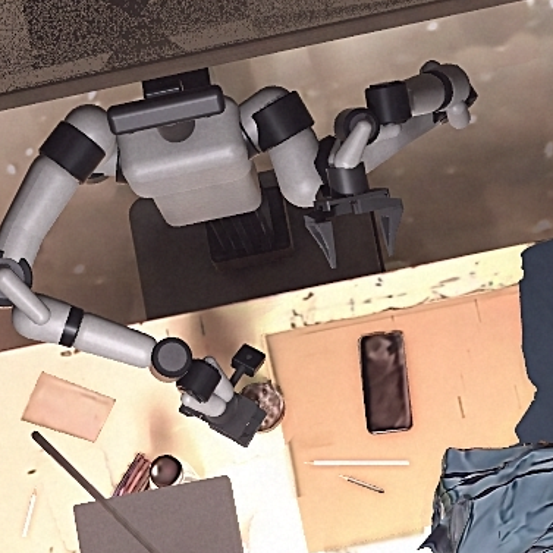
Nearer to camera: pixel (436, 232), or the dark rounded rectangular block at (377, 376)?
the dark rounded rectangular block at (377, 376)
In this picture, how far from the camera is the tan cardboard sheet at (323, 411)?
15.1 ft
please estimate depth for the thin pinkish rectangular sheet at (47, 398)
15.2 ft
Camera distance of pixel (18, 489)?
15.1 ft
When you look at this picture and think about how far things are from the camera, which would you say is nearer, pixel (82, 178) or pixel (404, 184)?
pixel (82, 178)
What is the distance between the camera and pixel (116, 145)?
14.1 ft
